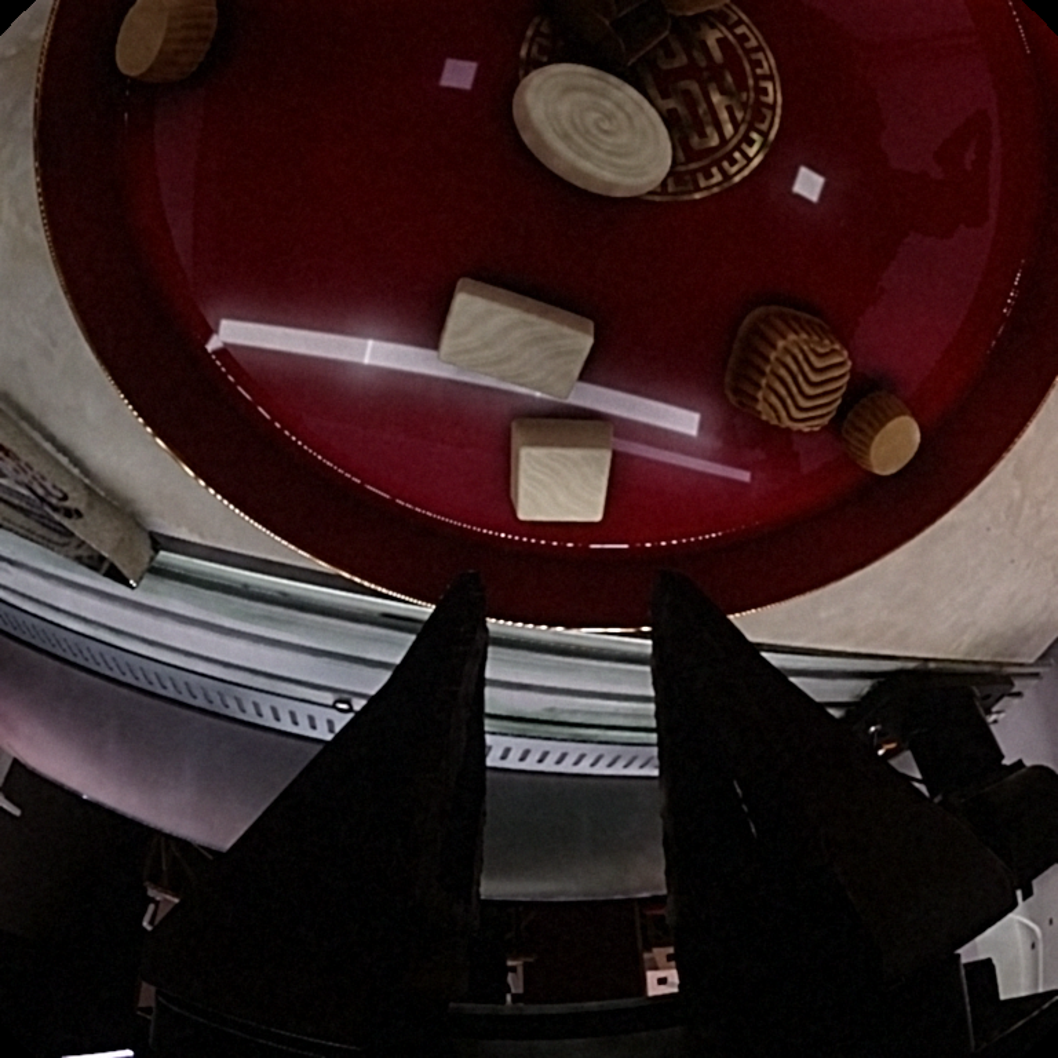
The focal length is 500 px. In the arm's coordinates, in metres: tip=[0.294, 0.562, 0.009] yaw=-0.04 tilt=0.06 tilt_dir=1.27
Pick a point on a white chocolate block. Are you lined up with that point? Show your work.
White chocolate block: at (551, 459)
Going straight down, the gripper lands at: (556, 473)
Error right in the image ~ -0.001 m
Error up in the image ~ 0.005 m
Image right, in the arm's axes = (cos(yaw), sin(yaw)) = (cos(-0.04), sin(-0.04)) = (0.999, -0.040)
Image up, in the arm's axes = (-sin(yaw), cos(yaw)) = (0.040, 0.999)
Move = error right * image right + error up * image up = -0.001 * (0.999, -0.040) + 0.005 * (0.040, 0.999) = (-0.001, 0.005) m
New position = tip + move = (0.294, 0.562) + (-0.001, 0.005) = (0.293, 0.567) m
Length of the move = sqrt((-0.001)**2 + 0.005**2) = 0.005 m
Lined up (within 0.02 m)? 0.005 < 0.02, so yes
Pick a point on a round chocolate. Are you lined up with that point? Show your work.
Round chocolate: at (874, 438)
Going straight down, the gripper lands at: (556, 473)
Error right in the image ~ 0.090 m
Error up in the image ~ 0.017 m
Image right, in the arm's axes = (cos(yaw), sin(yaw)) = (cos(-0.04), sin(-0.04)) = (0.999, -0.040)
Image up, in the arm's axes = (-sin(yaw), cos(yaw)) = (0.040, 0.999)
Move = error right * image right + error up * image up = 0.090 * (0.999, -0.040) + 0.017 * (0.040, 0.999) = (0.091, 0.013) m
New position = tip + move = (0.294, 0.562) + (0.091, 0.013) = (0.385, 0.575) m
Length of the move = sqrt(0.091**2 + 0.013**2) = 0.092 m
Lined up (within 0.02 m)? 0.092 >= 0.02, so no
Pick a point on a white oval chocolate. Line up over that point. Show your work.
White oval chocolate: at (608, 148)
Going straight down, the gripper lands at: (556, 473)
Error right in the image ~ 0.009 m
Error up in the image ~ 0.080 m
Image right, in the arm's axes = (cos(yaw), sin(yaw)) = (cos(-0.04), sin(-0.04)) = (0.999, -0.040)
Image up, in the arm's axes = (-sin(yaw), cos(yaw)) = (0.040, 0.999)
Move = error right * image right + error up * image up = 0.009 * (0.999, -0.040) + 0.080 * (0.040, 0.999) = (0.012, 0.080) m
New position = tip + move = (0.294, 0.562) + (0.012, 0.080) = (0.306, 0.642) m
Length of the move = sqrt(0.012**2 + 0.080**2) = 0.081 m
Lined up before moving (within 0.02 m)? 0.081 >= 0.02, so no
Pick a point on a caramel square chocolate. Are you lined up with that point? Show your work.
Caramel square chocolate: at (805, 376)
Going straight down, the gripper lands at: (556, 473)
Error right in the image ~ 0.061 m
Error up in the image ~ 0.032 m
Image right, in the arm's axes = (cos(yaw), sin(yaw)) = (cos(-0.04), sin(-0.04)) = (0.999, -0.040)
Image up, in the arm's axes = (-sin(yaw), cos(yaw)) = (0.040, 0.999)
Move = error right * image right + error up * image up = 0.061 * (0.999, -0.040) + 0.032 * (0.040, 0.999) = (0.062, 0.030) m
New position = tip + move = (0.294, 0.562) + (0.062, 0.030) = (0.356, 0.592) m
Length of the move = sqrt(0.062**2 + 0.030**2) = 0.069 m
Lined up (within 0.02 m)? 0.069 >= 0.02, so no
